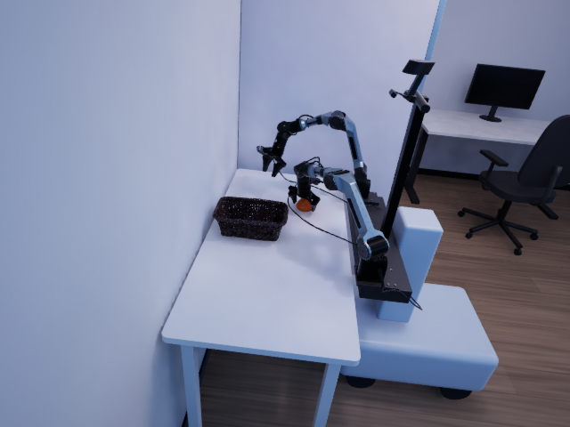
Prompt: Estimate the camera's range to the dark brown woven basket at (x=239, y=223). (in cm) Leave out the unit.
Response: 146

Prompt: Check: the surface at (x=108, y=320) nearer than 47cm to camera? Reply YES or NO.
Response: NO

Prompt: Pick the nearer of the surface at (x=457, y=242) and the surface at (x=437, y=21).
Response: surface at (x=437, y=21)

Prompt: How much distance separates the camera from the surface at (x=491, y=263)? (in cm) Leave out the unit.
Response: 277

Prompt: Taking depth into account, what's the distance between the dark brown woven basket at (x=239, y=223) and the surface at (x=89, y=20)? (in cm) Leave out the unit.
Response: 94

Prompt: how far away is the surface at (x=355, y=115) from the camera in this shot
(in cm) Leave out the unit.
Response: 193

